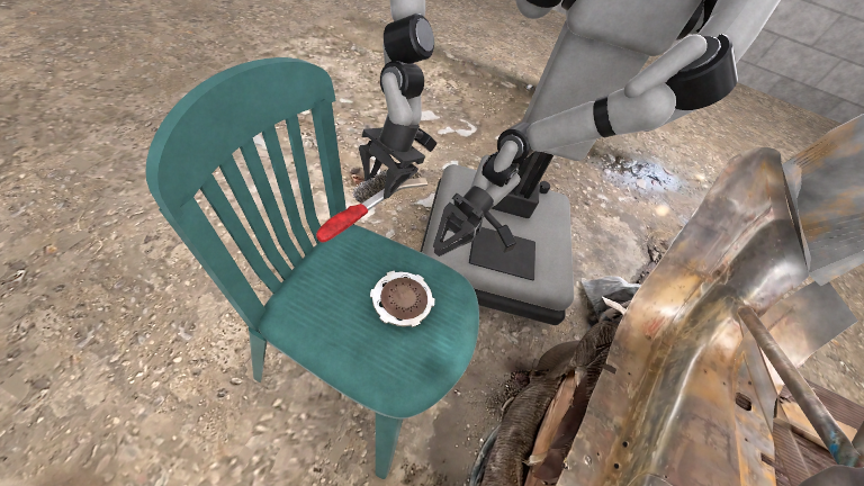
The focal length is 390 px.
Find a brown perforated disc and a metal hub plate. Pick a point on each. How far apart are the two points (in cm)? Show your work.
Brown perforated disc: at (407, 303), depth ≈ 77.4 cm
Metal hub plate: at (392, 320), depth ≈ 74.8 cm
Gap in the image plane ≈ 4.0 cm
Depth gap = 77.4 - 74.8 = 2.6 cm
Total distance = √(gap in the image plane² + depth gap²) = √(4.0² + 2.6²) = 4.8 cm
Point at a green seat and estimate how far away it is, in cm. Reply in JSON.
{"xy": [335, 343], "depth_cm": 72.7}
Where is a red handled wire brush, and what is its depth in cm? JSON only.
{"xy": [371, 188], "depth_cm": 73.4}
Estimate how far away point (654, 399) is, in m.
0.726
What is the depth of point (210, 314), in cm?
111.9
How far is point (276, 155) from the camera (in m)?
0.677
